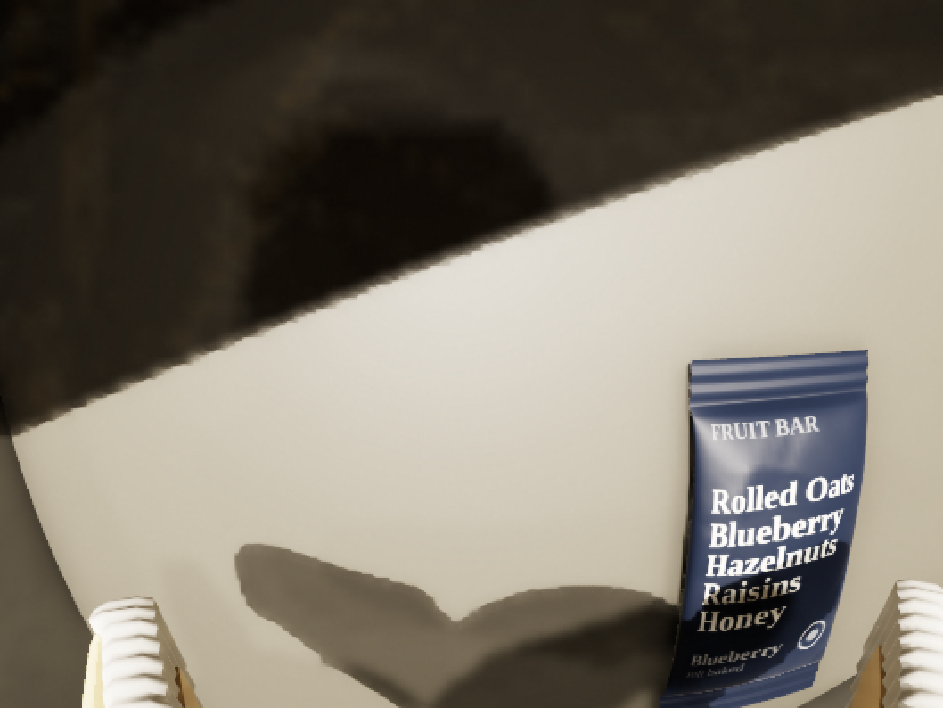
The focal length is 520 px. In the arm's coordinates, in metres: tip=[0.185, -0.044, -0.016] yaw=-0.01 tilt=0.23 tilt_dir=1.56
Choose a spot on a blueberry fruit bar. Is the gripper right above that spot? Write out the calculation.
Blueberry fruit bar: pixel (747, 642)
Where the gripper would land: (526, 561)
Gap right in the image ≈ 0.066 m
Gap up in the image ≈ -0.028 m
Image right, in the arm's axes = (cos(yaw), sin(yaw)) = (cos(-0.01), sin(-0.01)) = (1.000, -0.010)
Image up, in the arm's axes = (-sin(yaw), cos(yaw)) = (0.010, 1.000)
Move = gap right * image right + gap up * image up = 0.066 * (1.000, -0.010) + (-0.028) * (0.010, 1.000) = (0.066, -0.029) m
New position = tip + move = (0.185, -0.044) + (0.066, -0.029) = (0.251, -0.073) m
Distance to move = sqrt(0.066^2 + (-0.029)^2) = 0.072 m
Lined up (within 0.02 m)? 0.072 >= 0.02, so no
